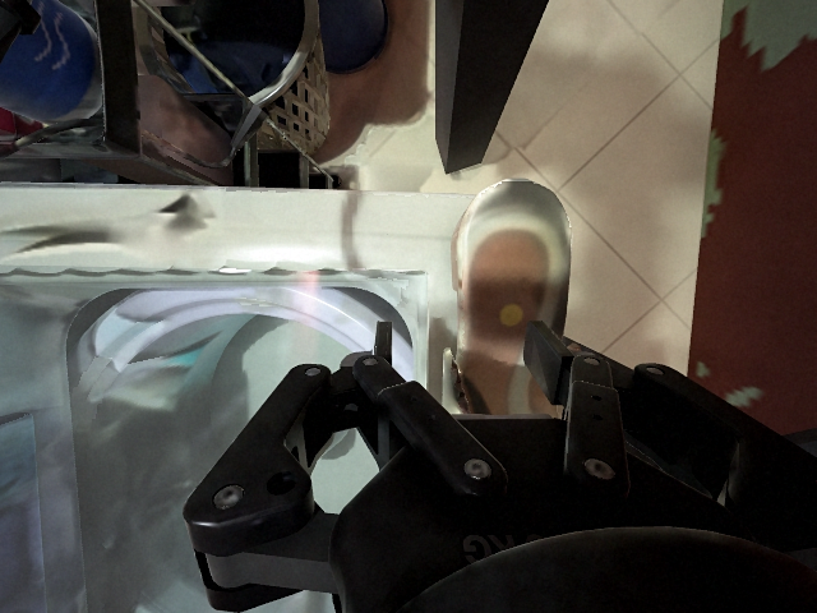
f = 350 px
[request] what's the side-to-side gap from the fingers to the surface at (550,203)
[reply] 5.4 cm right
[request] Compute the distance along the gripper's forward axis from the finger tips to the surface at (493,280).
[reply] 3.3 cm
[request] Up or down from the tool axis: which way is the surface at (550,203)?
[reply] up
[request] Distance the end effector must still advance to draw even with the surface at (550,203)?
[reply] 4.1 cm
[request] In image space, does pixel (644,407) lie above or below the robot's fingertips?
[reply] below
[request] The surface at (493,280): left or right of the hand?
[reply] right
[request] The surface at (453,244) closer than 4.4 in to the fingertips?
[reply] yes
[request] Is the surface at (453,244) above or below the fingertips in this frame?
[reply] above
